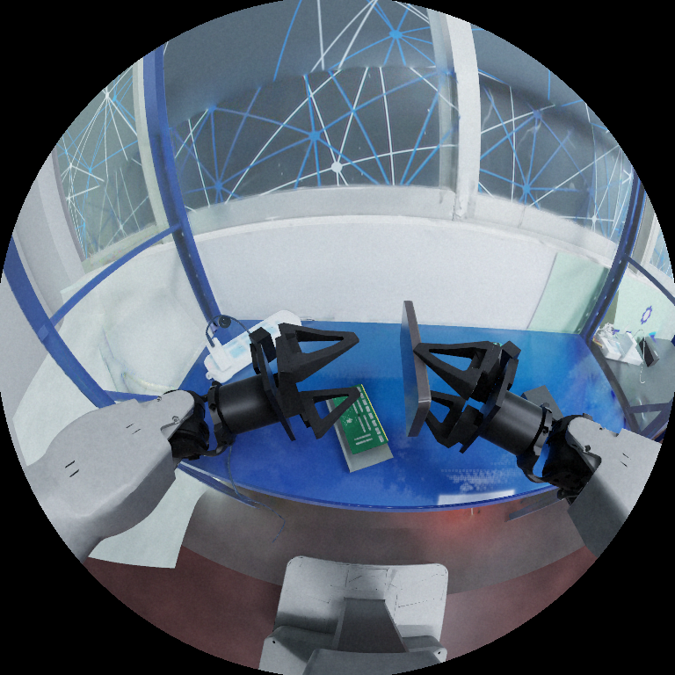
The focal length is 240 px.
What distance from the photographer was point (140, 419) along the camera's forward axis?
15.3 centimetres

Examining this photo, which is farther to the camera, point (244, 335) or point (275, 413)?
point (244, 335)

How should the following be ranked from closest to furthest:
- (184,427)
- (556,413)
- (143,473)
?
(143,473), (184,427), (556,413)

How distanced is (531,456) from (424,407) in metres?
0.125

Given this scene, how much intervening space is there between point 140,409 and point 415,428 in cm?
27.2

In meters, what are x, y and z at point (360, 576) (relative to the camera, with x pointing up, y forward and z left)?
(-0.706, 0.437, -0.069)

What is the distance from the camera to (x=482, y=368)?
0.176 meters

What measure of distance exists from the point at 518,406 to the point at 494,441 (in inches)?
1.68

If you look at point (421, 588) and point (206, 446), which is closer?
point (206, 446)

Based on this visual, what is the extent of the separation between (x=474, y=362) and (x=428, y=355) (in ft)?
0.151

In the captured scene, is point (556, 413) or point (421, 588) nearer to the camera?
point (556, 413)

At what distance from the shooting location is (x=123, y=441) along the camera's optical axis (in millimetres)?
127

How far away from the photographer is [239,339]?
19.52 inches

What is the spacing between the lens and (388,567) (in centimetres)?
45.1

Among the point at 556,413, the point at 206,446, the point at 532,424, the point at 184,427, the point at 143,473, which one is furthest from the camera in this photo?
the point at 556,413

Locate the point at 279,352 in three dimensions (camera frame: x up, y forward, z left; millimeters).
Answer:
(-13, 200, 50)

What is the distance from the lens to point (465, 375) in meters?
0.177

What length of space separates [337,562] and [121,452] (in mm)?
706

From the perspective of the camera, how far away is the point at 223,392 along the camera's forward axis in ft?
0.714

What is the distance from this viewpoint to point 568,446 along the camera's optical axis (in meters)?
0.131

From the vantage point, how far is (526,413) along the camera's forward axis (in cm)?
16.6

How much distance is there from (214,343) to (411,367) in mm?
358

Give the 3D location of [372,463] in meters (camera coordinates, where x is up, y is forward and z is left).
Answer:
(-0.185, 0.309, -0.051)
